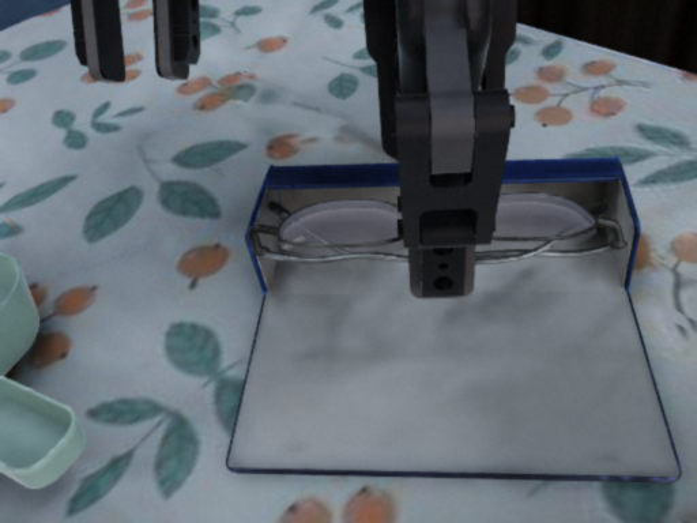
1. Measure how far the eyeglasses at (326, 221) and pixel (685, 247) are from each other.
Around 169 mm
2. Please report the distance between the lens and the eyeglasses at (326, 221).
Around 262 mm
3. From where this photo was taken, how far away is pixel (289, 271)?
Around 323 mm
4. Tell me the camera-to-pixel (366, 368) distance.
Around 278 mm
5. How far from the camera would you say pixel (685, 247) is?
Around 313 mm
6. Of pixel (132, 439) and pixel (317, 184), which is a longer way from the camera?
Pixel (317, 184)
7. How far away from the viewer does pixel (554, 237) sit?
Around 236 mm
